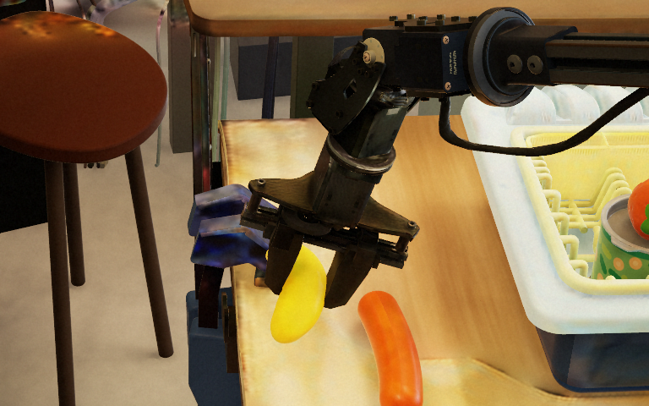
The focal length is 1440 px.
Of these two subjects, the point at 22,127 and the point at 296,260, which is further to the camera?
the point at 22,127

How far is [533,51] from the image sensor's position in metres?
0.668

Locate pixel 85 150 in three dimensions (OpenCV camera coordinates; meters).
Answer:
(-0.276, -0.061, 1.662)

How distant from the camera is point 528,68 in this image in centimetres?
67.2

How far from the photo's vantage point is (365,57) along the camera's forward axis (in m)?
0.746

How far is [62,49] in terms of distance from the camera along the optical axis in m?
1.851

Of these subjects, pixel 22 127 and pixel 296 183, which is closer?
pixel 296 183

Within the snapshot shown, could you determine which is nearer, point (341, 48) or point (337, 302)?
point (337, 302)

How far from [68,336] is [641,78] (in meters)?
1.332

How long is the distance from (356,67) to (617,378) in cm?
27.5

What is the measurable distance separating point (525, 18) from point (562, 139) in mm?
298

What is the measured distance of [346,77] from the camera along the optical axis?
0.762 m

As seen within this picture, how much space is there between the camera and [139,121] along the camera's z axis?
171.6cm

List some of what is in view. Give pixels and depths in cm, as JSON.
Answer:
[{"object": "toy sink", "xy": [574, 334], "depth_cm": 86.6}, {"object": "yellow banana", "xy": [292, 317], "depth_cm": 83.0}, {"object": "stool", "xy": [84, 114], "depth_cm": 172.2}]

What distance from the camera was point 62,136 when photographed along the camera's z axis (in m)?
1.680

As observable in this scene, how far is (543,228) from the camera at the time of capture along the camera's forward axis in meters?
0.896

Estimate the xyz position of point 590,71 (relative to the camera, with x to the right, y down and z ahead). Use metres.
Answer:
(0.120, -0.059, 0.647)

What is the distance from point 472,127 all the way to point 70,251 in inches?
48.41
